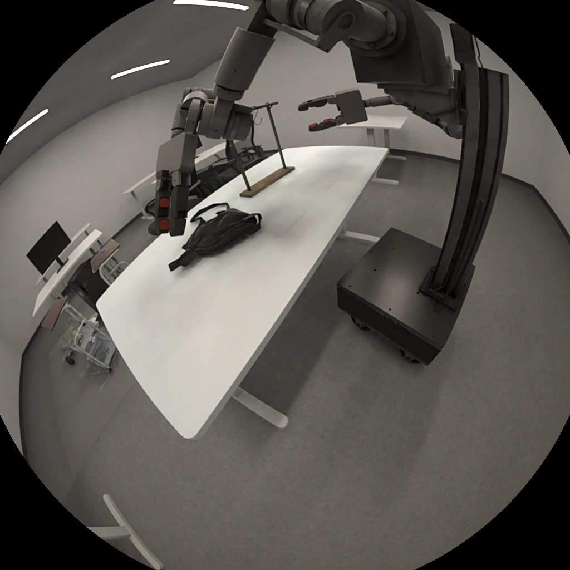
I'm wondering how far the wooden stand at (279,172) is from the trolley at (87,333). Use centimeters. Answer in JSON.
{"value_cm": 182.2}

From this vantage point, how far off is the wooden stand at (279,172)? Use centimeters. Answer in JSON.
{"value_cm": 99.5}

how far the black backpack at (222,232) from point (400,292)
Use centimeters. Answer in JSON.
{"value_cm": 70.8}

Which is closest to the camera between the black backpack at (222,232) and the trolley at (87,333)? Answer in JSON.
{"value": "black backpack"}

